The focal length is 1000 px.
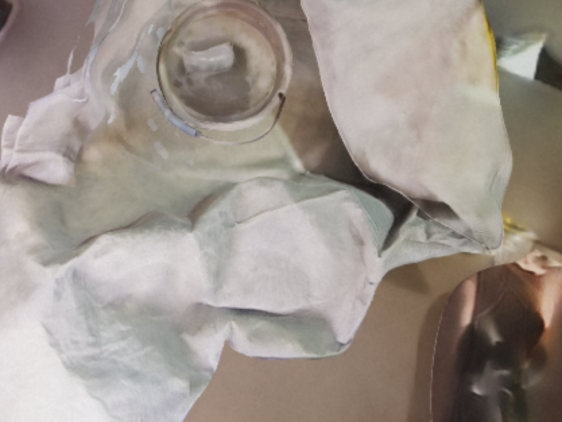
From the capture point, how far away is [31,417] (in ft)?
6.567

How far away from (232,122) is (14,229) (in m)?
0.511

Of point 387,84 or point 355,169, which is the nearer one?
point 387,84

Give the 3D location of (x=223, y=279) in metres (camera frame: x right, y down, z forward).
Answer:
(-0.123, 0.145, 2.118)

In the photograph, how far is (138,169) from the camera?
7.388 feet

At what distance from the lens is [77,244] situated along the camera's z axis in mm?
2059

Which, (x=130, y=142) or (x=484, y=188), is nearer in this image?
(x=484, y=188)

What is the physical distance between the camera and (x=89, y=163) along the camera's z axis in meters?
2.204

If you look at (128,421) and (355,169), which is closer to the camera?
(128,421)

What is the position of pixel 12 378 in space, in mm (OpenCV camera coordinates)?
(-540, 336, 1996)

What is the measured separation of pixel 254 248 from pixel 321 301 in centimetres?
18.1

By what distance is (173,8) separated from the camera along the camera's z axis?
2.346m

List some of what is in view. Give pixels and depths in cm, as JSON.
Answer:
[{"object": "round container", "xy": [198, 92], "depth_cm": 217.1}]

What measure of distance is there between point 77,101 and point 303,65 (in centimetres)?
56.1

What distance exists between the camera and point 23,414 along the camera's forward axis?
200.7 centimetres

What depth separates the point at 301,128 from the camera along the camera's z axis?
7.614ft

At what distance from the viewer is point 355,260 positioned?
2060 mm

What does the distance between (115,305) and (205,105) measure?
0.469m
